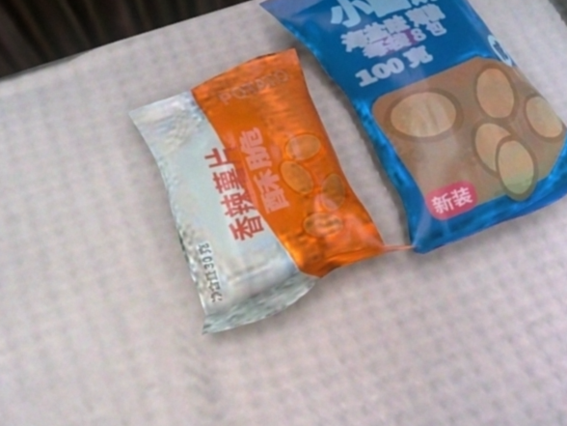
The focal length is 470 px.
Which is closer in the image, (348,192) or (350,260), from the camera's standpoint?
(350,260)

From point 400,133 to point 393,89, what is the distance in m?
0.02

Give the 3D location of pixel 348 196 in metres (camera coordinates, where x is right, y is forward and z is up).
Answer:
(0.033, 0.238, 0.008)

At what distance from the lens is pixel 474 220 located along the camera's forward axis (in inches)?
9.05

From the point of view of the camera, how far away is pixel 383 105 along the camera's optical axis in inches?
9.60

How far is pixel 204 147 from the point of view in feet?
0.77

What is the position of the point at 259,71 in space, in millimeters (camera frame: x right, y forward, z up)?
(-13, 264, 79)

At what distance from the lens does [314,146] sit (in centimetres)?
24.4

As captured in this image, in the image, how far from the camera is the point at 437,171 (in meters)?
0.23

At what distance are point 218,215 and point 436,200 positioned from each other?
105 millimetres

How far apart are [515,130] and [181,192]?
0.17 meters

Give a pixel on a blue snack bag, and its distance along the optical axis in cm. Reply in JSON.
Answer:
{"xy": [434, 133], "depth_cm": 23.3}

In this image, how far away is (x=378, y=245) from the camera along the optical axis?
0.23 metres

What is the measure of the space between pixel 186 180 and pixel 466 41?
161mm

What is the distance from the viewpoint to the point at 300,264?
23.3cm

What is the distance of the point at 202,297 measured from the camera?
0.732 ft

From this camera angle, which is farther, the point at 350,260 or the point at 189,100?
the point at 189,100

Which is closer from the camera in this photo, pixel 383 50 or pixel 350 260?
pixel 350 260
